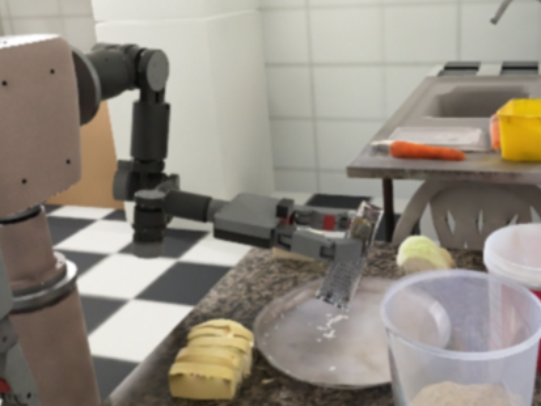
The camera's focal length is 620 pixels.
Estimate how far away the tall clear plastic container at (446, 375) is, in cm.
75.3
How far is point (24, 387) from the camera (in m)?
0.658
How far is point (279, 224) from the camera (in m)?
1.093
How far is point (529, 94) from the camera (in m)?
2.094
